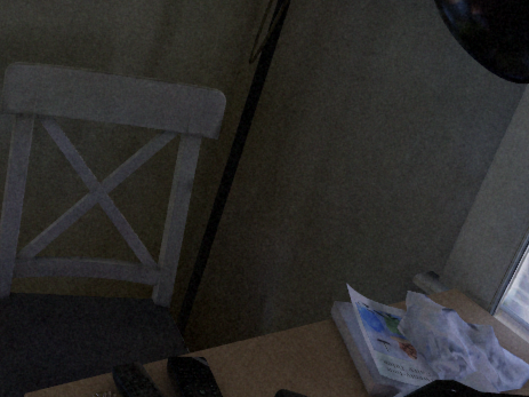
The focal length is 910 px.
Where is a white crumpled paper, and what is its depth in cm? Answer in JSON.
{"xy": [441, 330], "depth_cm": 142.1}
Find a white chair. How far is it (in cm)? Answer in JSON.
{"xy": [39, 331], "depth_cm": 170.7}
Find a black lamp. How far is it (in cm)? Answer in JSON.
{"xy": [511, 10], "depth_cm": 126.7}
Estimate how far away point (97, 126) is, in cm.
203.8
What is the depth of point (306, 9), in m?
2.02
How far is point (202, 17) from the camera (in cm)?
205.9
